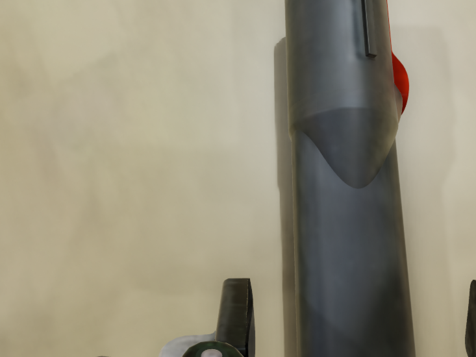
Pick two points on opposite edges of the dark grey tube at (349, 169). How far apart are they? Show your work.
Real size ≈ 3.2 cm
Endpoints: (292, 171), (398, 168)
Size in pixels = sqrt((398 - 292)^2 + (171 - 168)^2) = 106 px
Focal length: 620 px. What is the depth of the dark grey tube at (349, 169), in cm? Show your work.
Distance from the camera = focal length * real size / size in pixels = 620 * 3.2 / 106 = 18.7 cm
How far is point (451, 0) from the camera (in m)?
0.234
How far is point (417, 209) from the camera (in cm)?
20.3
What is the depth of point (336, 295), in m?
0.168
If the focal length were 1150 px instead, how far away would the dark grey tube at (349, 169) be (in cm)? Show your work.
Distance from the camera = focal length * real size / size in pixels = 1150 * 3.2 / 106 = 34.7 cm
